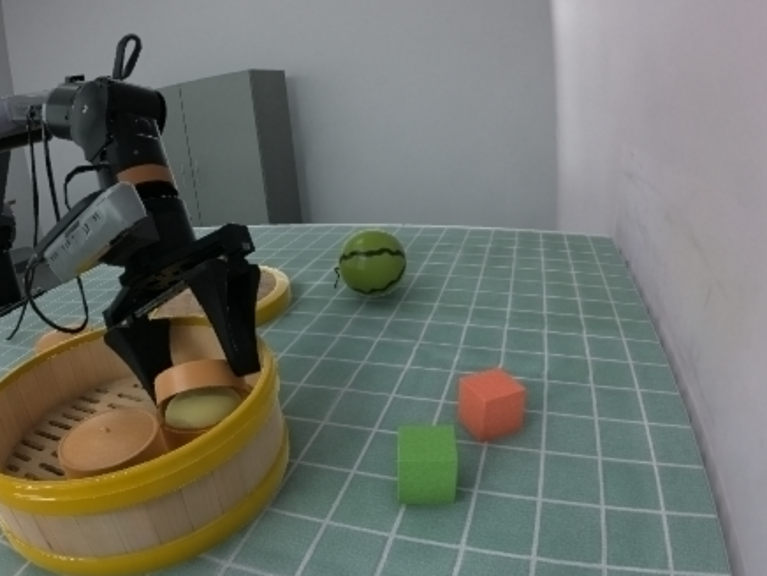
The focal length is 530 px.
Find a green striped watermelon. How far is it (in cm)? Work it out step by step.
Position in the image: (382, 258)
Endpoints: (347, 239), (398, 285)
Apparent size = √((398 − 347)² + (285 − 239)²) = 69 px
True size ≈ 7.4 cm
Depth = focal length × true size / apparent size = 530 × 7.4 / 69 = 56.8 cm
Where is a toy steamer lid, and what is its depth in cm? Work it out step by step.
Position in the image: (210, 374)
Endpoints: (154, 387), (233, 373)
Apparent size = √((233 − 154)² + (387 − 373)²) = 80 px
True size ≈ 5.2 cm
Depth = focal length × true size / apparent size = 530 × 5.2 / 80 = 34.5 cm
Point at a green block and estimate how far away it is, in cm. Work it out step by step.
Position in the image: (416, 478)
Endpoints: (427, 426), (427, 503)
Apparent size = 503 − 426 = 77 px
True size ≈ 4.5 cm
Depth = focal length × true size / apparent size = 530 × 4.5 / 77 = 31.0 cm
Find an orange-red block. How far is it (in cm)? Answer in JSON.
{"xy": [504, 404], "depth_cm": 33.0}
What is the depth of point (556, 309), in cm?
51.6
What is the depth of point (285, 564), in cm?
26.8
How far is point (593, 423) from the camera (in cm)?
34.0
